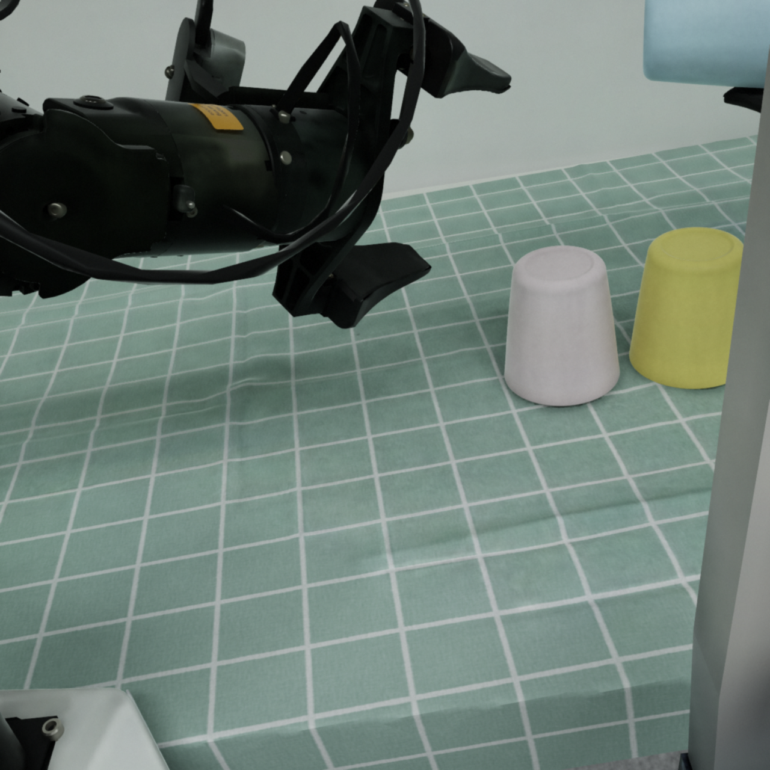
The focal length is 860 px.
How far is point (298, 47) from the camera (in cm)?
79.4
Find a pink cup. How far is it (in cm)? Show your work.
Position in the image: (553, 311)
Edges: (561, 245), (561, 406)
Size in pixels = 406 - 245 = 161 px
Real size ≈ 10.2 cm
Depth = focal length * real size / size in pixels = 860 * 10.2 / 161 = 54.5 cm
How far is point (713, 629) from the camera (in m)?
0.204
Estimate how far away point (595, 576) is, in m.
0.432
